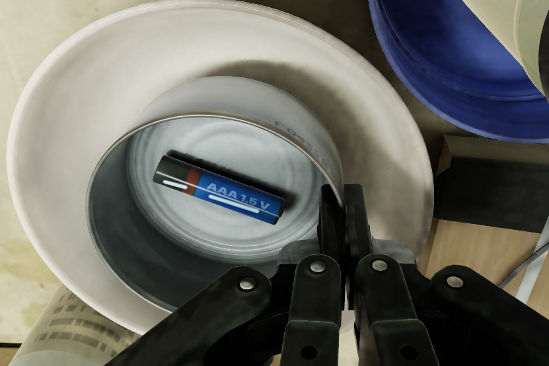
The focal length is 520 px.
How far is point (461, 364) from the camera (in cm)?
13.6
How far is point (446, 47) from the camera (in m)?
0.198
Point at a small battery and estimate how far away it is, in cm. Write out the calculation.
Position in the image: (240, 201)
Edge pixels: (157, 167), (282, 213)
Size in the image = sqrt((282 - 157)**2 + (213 - 167)**2) = 133 px
Real size ~ 4.8 cm
Distance = focal length * real size / size in the image = 520 * 4.8 / 133 = 18.8 cm
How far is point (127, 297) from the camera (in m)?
0.208
